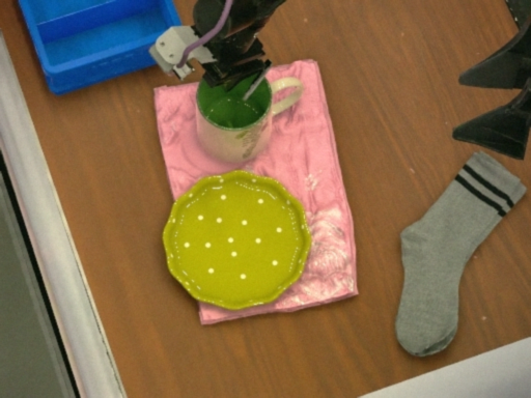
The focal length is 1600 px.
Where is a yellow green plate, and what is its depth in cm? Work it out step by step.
Pixel: (225, 247)
Edges: (166, 256), (307, 223)
Apparent span = sqrt((307 - 166)^2 + (256 - 223)^2) = 145 px
True span: about 19.6 cm
Depth = focal length * true span / apparent span = 1600 * 19.6 / 145 = 216.3 cm
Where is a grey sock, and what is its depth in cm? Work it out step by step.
Pixel: (445, 240)
Edges: (399, 342), (490, 156)
Apparent span = sqrt((490 - 399)^2 + (342 - 156)^2) = 207 px
True span: about 29.6 cm
Depth = focal length * true span / apparent span = 1600 * 29.6 / 207 = 228.8 cm
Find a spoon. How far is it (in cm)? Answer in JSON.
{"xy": [244, 97], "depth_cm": 217.1}
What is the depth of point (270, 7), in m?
1.963
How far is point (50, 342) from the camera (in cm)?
274.1
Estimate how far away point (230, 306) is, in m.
2.122
